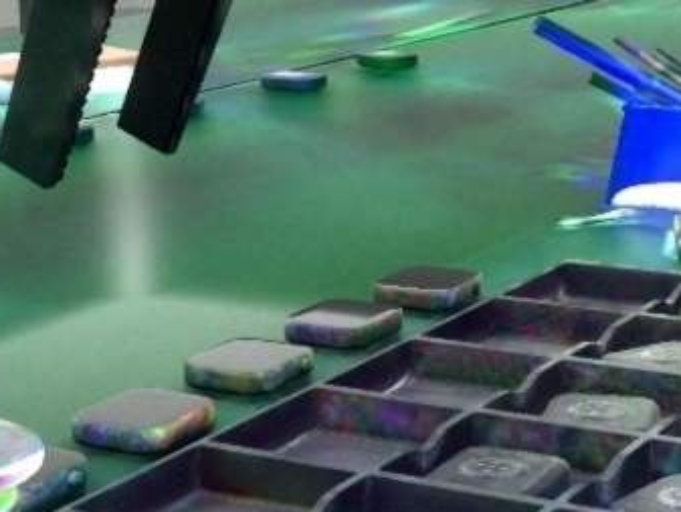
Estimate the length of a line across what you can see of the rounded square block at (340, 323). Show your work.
True span ≈ 5.1 cm
Opposite edges: (284, 323), (401, 323)
Span in the image = 401 − 284 = 117 px
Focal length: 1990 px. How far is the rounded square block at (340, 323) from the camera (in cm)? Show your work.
Distance from the camera = focal length × true span ÷ span in the image = 1990 × 5.1 ÷ 117 = 86.7 cm
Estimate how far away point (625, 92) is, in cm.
107.9
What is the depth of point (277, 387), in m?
0.767
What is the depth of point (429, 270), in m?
0.920
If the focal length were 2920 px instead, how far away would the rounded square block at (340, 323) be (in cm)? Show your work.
Distance from the camera = focal length × true span ÷ span in the image = 2920 × 5.1 ÷ 117 = 127.3 cm
